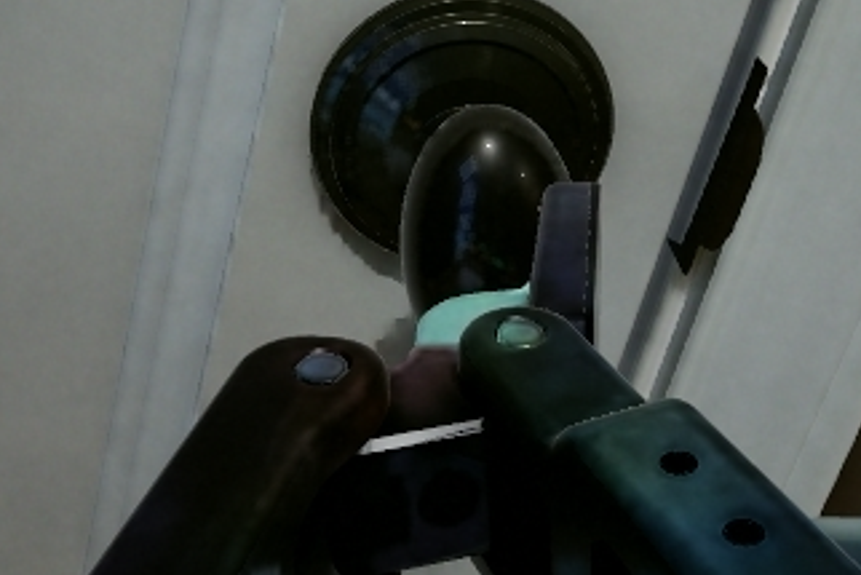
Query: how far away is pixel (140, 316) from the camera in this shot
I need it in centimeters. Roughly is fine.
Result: 29
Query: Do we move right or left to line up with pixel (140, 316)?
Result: left
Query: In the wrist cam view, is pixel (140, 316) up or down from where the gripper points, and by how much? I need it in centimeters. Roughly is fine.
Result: 7 down
